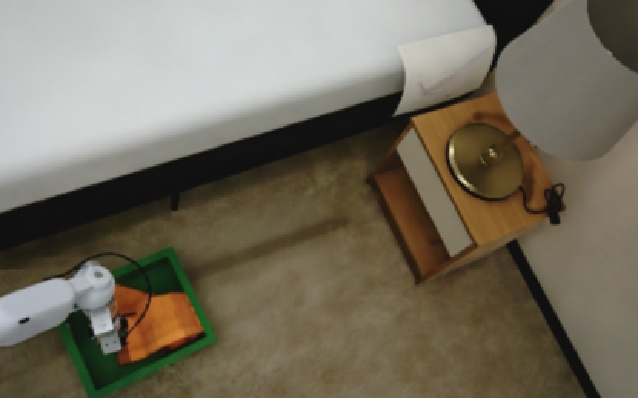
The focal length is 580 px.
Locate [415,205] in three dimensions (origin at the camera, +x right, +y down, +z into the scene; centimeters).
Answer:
(33.0, 2.2, 193.9)

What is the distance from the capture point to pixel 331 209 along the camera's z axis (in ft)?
6.36

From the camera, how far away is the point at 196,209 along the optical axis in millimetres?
1823

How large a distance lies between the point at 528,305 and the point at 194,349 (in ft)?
3.77

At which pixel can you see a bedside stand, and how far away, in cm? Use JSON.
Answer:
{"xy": [452, 234], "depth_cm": 161.1}

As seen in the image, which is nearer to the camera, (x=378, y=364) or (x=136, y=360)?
(x=136, y=360)

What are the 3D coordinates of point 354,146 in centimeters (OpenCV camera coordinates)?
(12.8, -18.5, 205.4)

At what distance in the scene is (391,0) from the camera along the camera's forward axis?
1638 millimetres

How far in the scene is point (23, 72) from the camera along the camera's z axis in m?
1.29

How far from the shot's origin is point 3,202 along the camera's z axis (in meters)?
1.29

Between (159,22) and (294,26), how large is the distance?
0.33 metres

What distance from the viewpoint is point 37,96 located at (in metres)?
1.27

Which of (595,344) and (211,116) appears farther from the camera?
(595,344)

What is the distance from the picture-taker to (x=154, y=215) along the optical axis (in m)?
1.78

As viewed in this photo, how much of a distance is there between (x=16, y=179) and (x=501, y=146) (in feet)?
3.77

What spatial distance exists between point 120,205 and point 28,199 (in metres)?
0.24

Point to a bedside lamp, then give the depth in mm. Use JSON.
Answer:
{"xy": [614, 42], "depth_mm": 1288}

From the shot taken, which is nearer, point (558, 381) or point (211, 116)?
point (211, 116)

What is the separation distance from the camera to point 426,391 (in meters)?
1.78
